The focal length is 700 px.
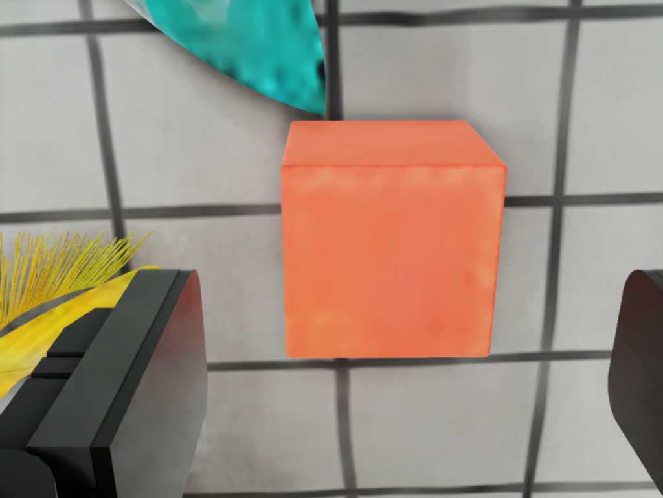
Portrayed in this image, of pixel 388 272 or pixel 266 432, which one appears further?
pixel 266 432

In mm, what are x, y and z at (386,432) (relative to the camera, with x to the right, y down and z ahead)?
(13, 45, 171)

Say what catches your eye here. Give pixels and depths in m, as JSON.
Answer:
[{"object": "small orange cube", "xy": [409, 233], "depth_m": 0.114}, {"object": "colourful feather shuttlecock", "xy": [35, 339], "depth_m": 0.137}]

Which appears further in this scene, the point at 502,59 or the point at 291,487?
the point at 291,487

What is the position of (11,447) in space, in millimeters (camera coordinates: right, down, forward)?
(-28, 17, 61)

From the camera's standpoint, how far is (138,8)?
11.8 centimetres

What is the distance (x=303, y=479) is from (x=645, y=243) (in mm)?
98

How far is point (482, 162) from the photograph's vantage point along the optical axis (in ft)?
0.364

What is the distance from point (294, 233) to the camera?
114mm

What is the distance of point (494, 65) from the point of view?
0.456 ft

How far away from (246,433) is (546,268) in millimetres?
81

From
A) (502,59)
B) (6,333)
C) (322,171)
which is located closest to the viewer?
(322,171)

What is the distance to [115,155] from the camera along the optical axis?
145 millimetres

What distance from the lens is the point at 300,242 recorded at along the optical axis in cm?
11.5

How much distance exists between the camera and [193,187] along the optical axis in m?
0.148

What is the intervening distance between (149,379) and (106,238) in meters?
0.092

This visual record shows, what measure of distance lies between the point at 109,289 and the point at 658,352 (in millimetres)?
94

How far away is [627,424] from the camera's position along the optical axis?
9.0 centimetres
